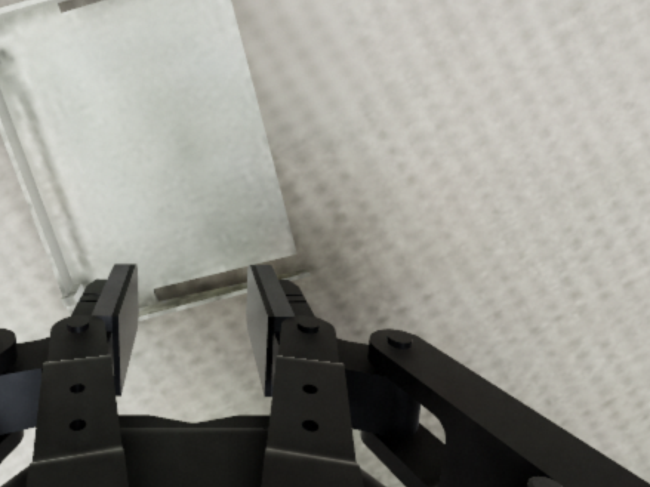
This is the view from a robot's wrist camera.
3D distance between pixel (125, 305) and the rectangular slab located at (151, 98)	10.3 centimeters
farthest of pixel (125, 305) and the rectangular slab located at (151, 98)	the rectangular slab located at (151, 98)
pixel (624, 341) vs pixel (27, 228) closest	pixel (27, 228)
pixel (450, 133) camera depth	23.0 centimeters
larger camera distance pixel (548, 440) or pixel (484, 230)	pixel (484, 230)
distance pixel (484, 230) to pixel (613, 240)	5.9 centimeters
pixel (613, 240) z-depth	26.7 centimeters
